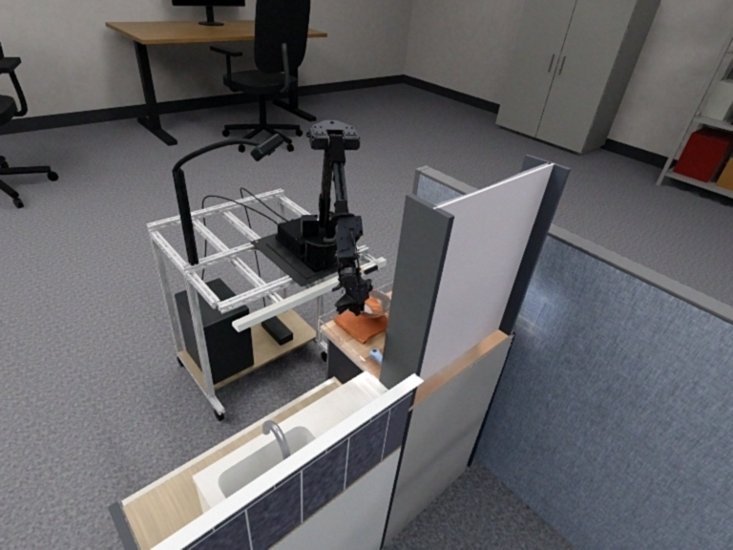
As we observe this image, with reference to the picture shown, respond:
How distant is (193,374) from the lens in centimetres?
153.5

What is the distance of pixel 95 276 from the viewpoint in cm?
205.7

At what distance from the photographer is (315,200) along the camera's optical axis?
9.373ft

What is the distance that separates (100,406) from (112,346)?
289mm

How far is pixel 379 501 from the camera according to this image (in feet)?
3.308

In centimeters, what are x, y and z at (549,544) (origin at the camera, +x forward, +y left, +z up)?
(125.3, -51.0, -75.3)

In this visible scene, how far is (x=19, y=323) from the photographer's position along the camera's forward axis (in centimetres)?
178.0

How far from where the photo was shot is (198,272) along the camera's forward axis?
214.2 cm

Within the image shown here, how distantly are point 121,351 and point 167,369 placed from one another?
0.209m

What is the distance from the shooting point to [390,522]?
1.149 m

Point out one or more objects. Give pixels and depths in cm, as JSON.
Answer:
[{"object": "kitchen cabinet", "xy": [166, 476], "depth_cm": 83.0}]

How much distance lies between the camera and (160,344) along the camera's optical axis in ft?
5.739

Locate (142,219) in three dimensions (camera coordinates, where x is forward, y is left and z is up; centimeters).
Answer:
(249.9, 124.6, 31.1)

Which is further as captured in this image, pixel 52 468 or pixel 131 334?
pixel 131 334

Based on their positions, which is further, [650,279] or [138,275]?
[138,275]

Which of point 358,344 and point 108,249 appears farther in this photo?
point 108,249

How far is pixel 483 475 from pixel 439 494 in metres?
0.165

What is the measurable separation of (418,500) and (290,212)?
6.150ft
